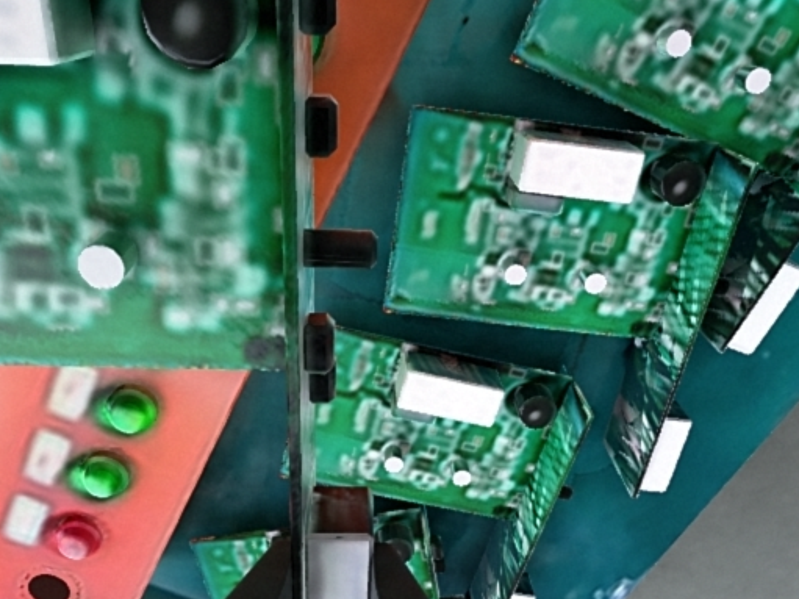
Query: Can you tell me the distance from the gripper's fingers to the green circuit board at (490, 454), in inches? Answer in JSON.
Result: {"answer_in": 5.5}
